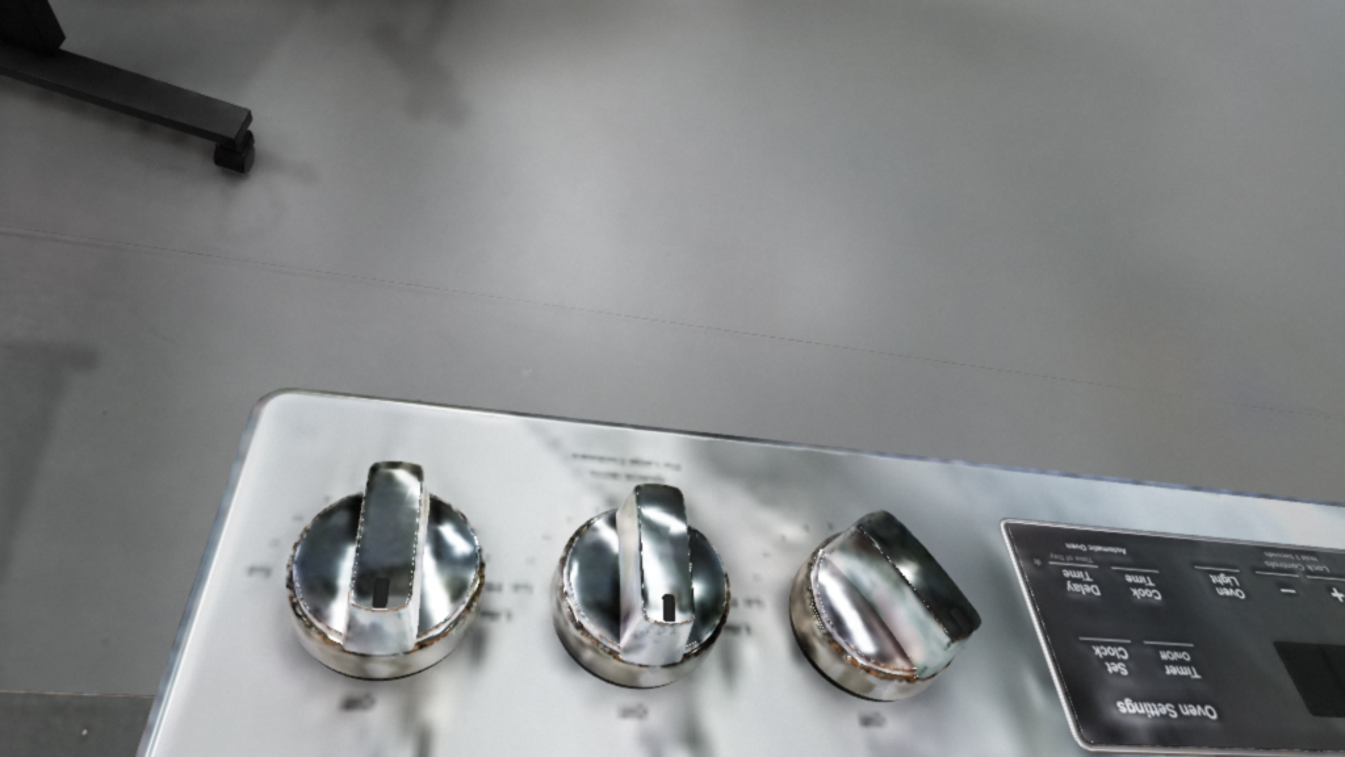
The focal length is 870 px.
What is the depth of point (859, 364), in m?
1.42
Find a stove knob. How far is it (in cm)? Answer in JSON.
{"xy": [637, 598], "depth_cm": 21.6}
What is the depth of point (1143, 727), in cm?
26.7
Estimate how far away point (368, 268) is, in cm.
126.1
